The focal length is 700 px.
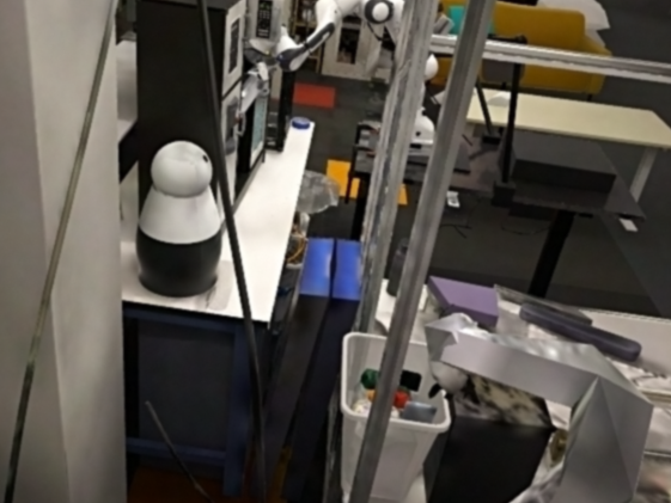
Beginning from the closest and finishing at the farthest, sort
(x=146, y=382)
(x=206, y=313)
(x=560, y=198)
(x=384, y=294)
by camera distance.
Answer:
(x=206, y=313) → (x=146, y=382) → (x=384, y=294) → (x=560, y=198)

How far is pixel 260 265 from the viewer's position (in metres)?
2.540

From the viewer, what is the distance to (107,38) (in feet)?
5.065

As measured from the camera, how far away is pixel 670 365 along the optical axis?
2.592m

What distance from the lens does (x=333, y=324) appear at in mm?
2237

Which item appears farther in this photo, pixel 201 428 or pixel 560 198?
pixel 560 198

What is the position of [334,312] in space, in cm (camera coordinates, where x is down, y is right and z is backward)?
(19.2, -0.4, -220.9)

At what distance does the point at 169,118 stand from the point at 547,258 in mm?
1909

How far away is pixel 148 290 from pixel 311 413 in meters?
0.715

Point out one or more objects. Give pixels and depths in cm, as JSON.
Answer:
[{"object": "dark rounded bar", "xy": [543, 320], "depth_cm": 266.1}, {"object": "lilac box", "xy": [477, 308], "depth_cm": 257.6}]

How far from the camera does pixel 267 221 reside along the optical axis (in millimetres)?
2826

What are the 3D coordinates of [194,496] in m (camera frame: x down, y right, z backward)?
(0.949, -0.546, -2.694)

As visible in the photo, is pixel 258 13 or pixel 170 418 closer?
pixel 258 13

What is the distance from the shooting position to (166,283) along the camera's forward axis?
7.427 feet

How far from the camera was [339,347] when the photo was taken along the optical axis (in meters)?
2.294

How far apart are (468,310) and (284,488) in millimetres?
988

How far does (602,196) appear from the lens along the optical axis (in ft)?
9.788

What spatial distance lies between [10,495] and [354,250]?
139.9 cm
